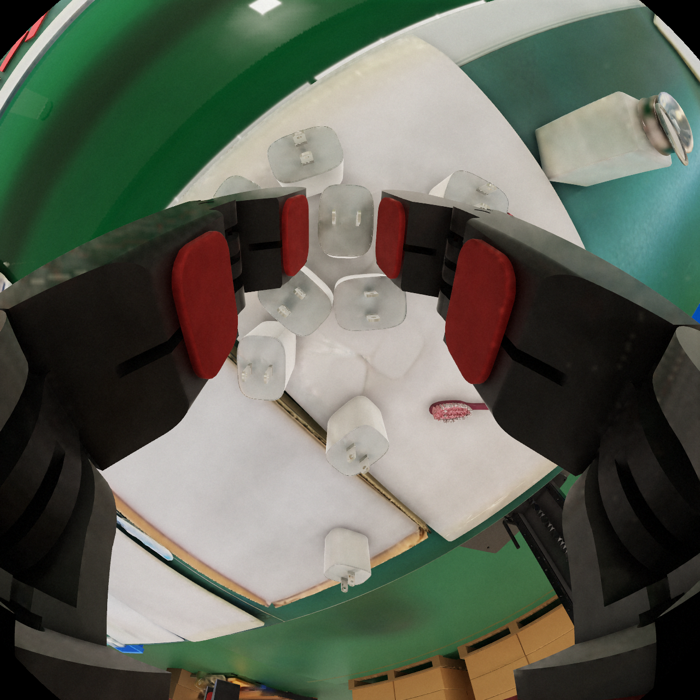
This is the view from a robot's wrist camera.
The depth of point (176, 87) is 18 cm.
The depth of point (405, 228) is 12 cm.
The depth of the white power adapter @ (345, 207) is 16 cm.
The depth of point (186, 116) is 19 cm.
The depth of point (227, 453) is 25 cm.
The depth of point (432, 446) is 25 cm.
